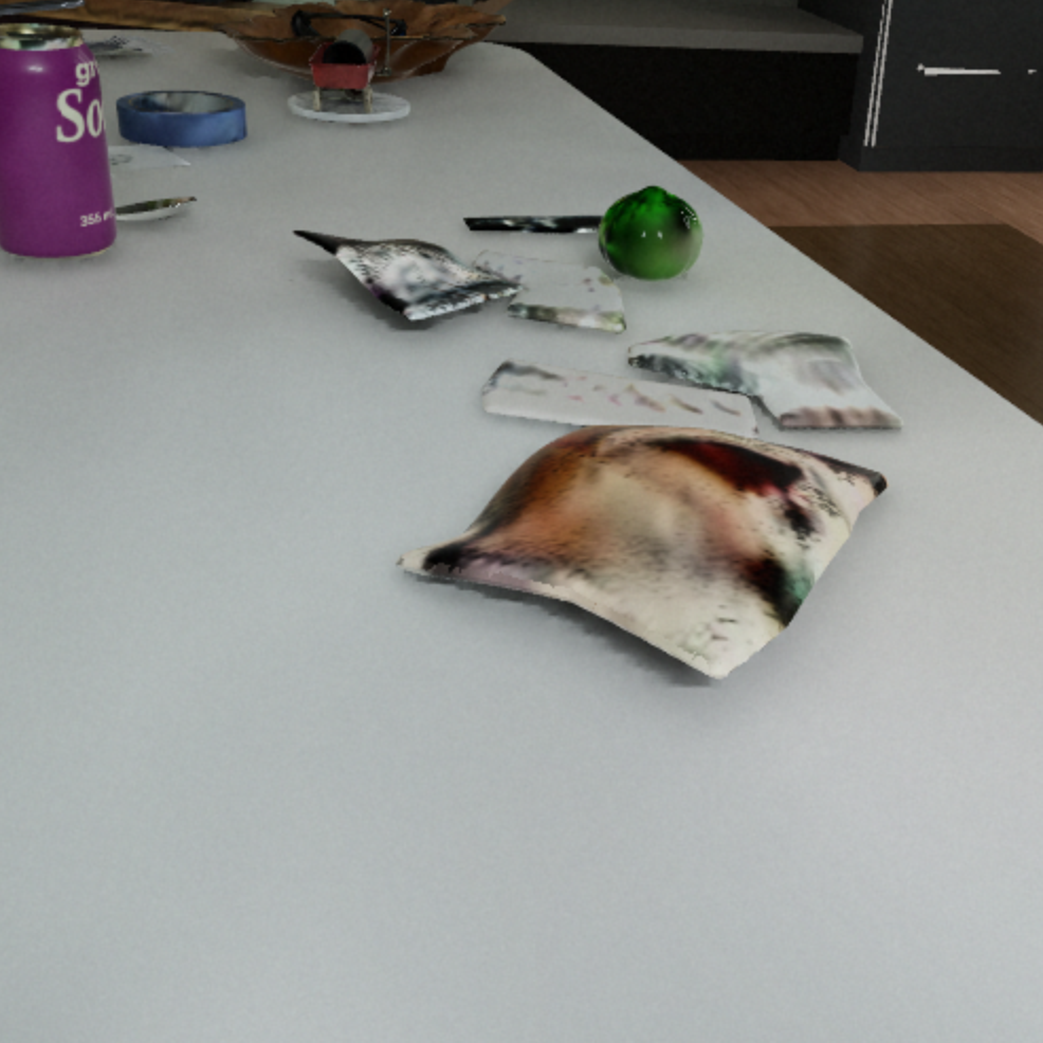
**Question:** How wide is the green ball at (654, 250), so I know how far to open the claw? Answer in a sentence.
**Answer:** The green ball at (654, 250) has a width of 62 mm.

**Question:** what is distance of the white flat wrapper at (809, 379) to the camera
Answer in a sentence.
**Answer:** The white flat wrapper at (809, 379) sits 685 mm from the camera.

